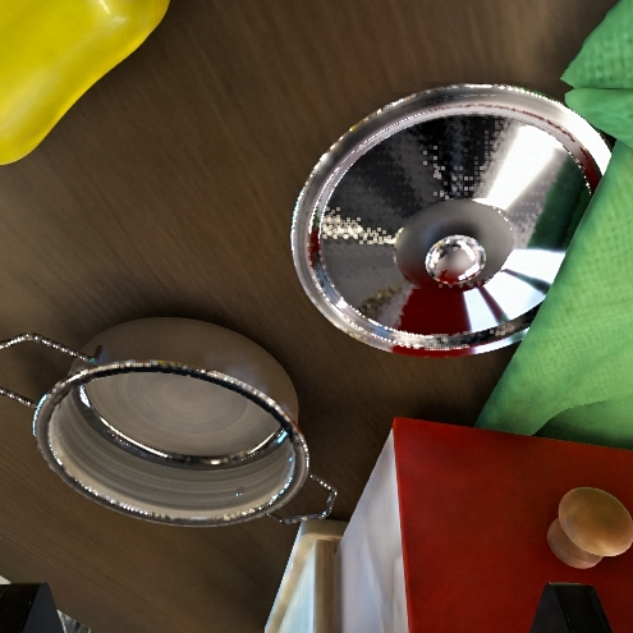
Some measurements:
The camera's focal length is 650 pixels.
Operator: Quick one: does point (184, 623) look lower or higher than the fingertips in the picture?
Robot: lower
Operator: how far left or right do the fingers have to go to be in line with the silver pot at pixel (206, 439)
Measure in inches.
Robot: 1.5 inches left
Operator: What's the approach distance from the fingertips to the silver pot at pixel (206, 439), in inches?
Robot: 5.0 inches
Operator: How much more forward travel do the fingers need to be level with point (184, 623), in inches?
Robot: 6.7 inches
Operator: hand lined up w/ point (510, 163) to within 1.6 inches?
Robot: no
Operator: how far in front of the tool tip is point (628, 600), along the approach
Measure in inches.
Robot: 1.7 inches
